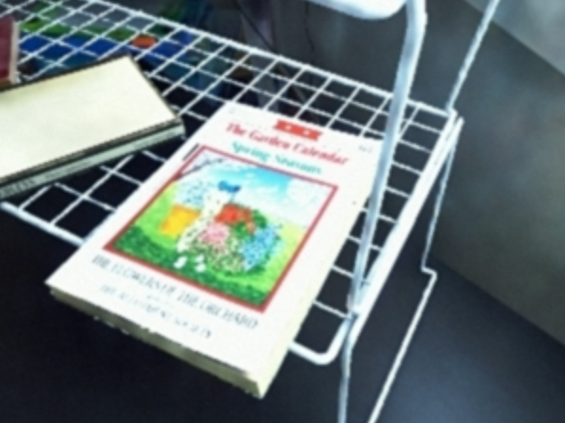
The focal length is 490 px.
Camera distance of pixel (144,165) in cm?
63.8 centimeters
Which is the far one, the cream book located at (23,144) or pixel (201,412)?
Pixel (201,412)
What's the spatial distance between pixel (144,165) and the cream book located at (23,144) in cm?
29.1 centimeters
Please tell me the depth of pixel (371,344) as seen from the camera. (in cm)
46.4 centimeters
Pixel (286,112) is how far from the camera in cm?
146.6 centimeters
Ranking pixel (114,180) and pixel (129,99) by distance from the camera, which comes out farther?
Pixel (114,180)
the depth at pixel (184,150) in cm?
34.9 centimeters
